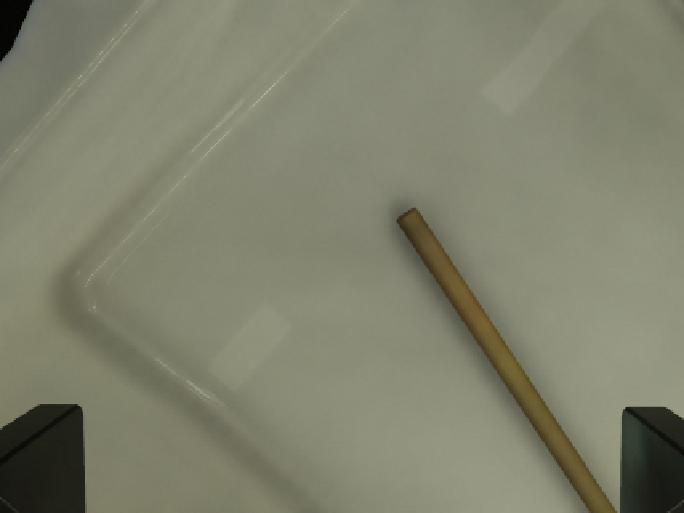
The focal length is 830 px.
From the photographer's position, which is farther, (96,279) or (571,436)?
(571,436)

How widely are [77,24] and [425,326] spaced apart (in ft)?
0.515

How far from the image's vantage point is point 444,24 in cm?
26.9

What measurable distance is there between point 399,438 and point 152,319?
0.297 feet

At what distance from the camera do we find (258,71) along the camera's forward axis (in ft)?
0.845

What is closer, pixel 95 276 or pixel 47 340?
pixel 47 340

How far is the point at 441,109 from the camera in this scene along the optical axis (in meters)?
0.271

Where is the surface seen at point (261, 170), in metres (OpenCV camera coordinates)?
(-0.026, -0.027, 0.266)

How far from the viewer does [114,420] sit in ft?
0.748

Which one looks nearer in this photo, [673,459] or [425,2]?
[673,459]

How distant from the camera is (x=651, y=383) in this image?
0.289 m

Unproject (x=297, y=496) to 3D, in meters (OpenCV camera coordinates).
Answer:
(-0.015, 0.078, 0.272)

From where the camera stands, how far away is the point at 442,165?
27.3 centimetres

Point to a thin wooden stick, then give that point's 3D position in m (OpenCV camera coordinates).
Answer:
(582,473), at (0.082, 0.074, 0.280)

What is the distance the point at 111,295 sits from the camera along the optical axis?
0.863ft

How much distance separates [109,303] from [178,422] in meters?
0.044

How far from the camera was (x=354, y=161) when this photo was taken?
269mm
